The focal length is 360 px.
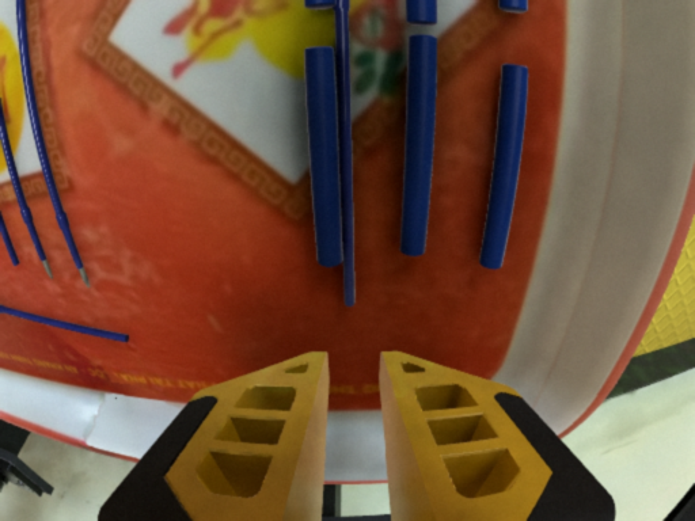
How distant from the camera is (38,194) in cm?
8.8

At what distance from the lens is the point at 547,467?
0.136ft

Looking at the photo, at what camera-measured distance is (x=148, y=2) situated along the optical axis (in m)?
0.063

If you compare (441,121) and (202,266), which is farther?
(202,266)

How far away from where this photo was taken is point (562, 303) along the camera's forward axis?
0.106 m

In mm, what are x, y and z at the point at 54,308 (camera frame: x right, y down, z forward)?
(-122, 20, 113)

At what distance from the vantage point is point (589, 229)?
90 mm

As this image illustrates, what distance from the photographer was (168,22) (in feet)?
0.217

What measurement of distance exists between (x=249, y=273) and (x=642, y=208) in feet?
0.378

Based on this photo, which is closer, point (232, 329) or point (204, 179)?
point (204, 179)

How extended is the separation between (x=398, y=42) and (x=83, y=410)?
0.203 metres

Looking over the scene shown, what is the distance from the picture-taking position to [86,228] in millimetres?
95

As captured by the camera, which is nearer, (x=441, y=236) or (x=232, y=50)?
(x=232, y=50)

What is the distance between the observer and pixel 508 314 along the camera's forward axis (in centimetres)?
11.1

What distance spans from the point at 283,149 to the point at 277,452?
0.067 metres

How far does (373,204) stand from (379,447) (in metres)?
0.097

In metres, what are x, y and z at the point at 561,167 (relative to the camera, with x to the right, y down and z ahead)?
(0.059, -0.026, 0.085)
